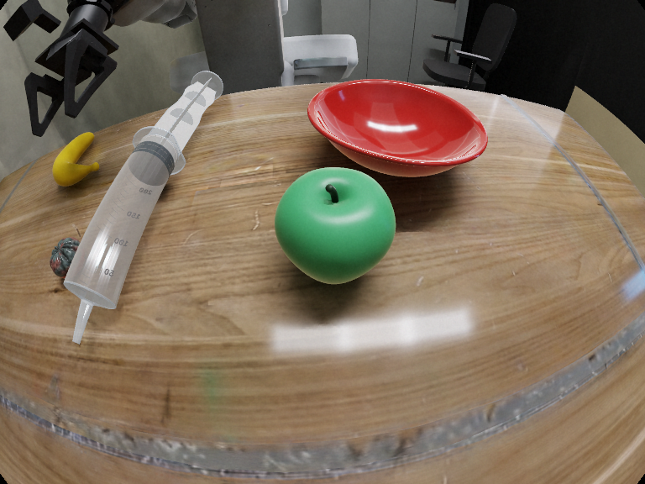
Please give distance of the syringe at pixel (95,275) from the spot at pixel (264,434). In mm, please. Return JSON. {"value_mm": 150}
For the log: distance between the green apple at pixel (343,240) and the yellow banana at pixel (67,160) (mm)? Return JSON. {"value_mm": 435}
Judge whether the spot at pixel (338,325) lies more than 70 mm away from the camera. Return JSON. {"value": true}
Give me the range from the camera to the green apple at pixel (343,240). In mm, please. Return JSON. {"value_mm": 126}
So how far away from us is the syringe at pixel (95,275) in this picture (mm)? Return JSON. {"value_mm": 140}
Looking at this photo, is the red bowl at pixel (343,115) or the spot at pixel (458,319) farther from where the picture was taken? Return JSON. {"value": "red bowl at pixel (343,115)"}
